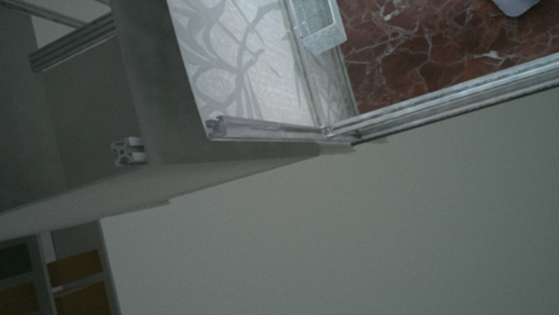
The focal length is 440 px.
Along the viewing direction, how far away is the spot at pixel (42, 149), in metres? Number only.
1.99
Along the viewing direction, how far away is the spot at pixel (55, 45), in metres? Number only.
1.99
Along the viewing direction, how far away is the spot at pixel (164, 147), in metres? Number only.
0.75
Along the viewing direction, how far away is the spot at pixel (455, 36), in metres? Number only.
1.37
